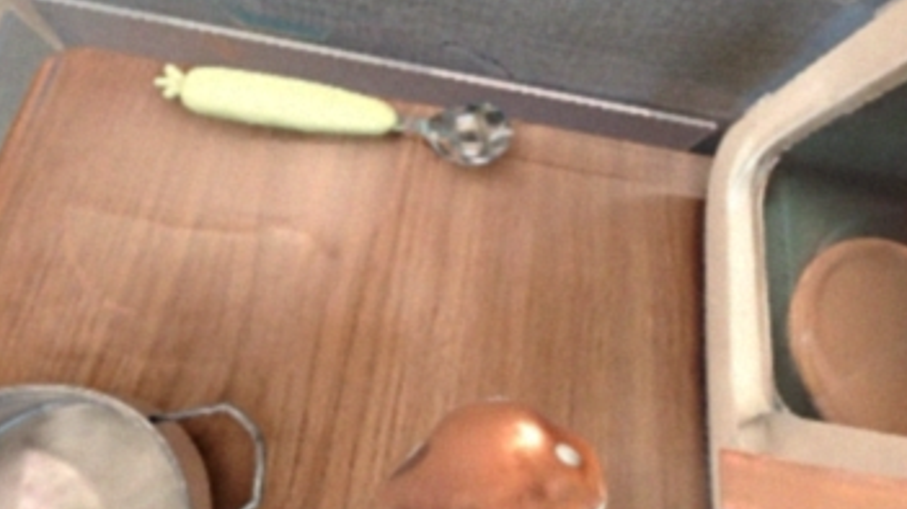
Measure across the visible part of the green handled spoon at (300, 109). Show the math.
Real span ≈ 14.5 cm
Opposite edges: (163, 91), (511, 139)
Span in pixels = √((511 − 163)² + (139 − 91)²) = 351 px
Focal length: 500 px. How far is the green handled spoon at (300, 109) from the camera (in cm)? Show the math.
Distance from the camera = focal length × real span ÷ span in pixels = 500 × 14.5 ÷ 351 = 20.7 cm
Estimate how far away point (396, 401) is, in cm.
19.2
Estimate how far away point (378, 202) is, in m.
0.215
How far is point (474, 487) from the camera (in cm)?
10.4
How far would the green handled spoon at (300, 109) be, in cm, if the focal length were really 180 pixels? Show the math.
Distance from the camera = focal length × real span ÷ span in pixels = 180 × 14.5 ÷ 351 = 7.4 cm
